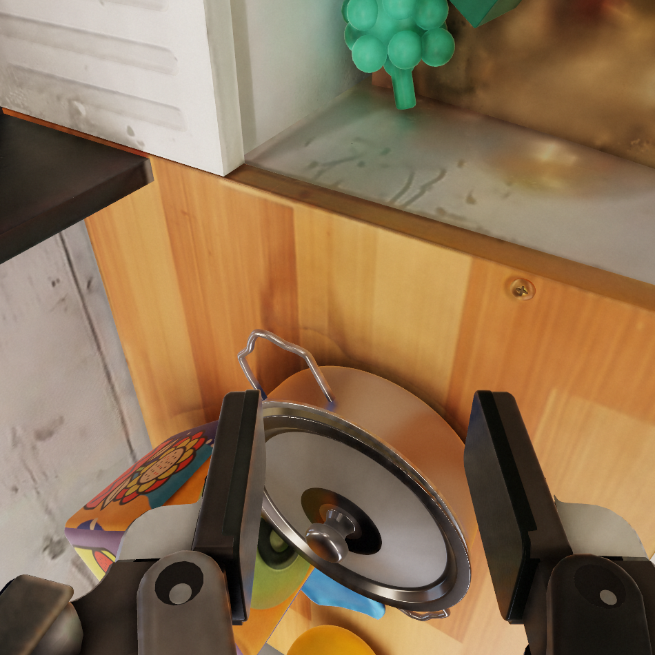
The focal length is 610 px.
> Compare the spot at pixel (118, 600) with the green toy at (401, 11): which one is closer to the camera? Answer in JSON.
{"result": "spot at pixel (118, 600)"}
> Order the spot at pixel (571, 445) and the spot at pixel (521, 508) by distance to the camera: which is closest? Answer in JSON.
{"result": "spot at pixel (521, 508)"}
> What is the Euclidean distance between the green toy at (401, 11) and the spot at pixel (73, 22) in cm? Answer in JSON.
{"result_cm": 11.1}
